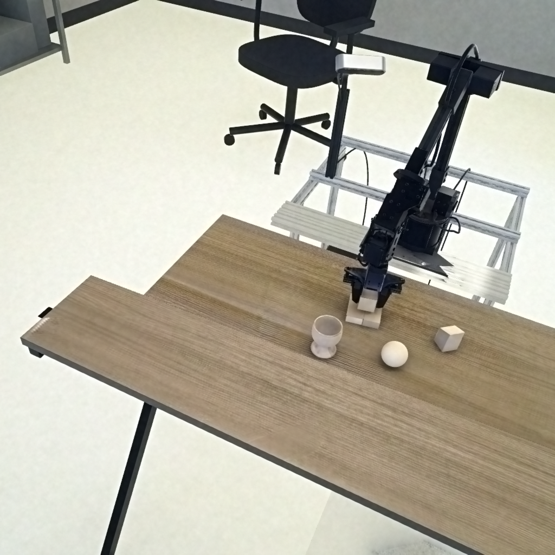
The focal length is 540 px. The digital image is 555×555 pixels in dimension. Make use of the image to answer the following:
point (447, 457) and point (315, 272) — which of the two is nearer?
point (447, 457)

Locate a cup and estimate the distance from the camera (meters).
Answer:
[322, 327], 0.889 meters

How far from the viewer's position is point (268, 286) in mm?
1005

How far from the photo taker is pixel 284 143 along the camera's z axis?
8.797 ft

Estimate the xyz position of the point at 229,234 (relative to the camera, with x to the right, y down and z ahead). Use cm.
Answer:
(-9.9, -8.8, 111.1)

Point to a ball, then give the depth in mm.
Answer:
[394, 354], 858 mm

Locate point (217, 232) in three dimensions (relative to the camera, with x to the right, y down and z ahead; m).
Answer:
(-0.125, -0.094, 1.115)

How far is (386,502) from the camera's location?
573 millimetres

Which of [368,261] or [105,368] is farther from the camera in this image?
[368,261]

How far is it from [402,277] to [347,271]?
0.194 meters

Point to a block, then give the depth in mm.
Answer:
(450, 336), 889 mm

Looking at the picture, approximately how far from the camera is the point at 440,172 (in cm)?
99.7

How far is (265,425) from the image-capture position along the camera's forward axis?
632mm

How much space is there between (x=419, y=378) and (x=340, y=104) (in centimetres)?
62.8

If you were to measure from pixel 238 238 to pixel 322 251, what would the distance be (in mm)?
174

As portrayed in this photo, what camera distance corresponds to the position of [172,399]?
2.127 ft

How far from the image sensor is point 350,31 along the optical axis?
226.8cm

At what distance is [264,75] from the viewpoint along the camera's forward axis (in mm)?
2468

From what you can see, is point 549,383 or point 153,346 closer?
point 153,346

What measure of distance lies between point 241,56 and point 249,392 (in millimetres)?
2215
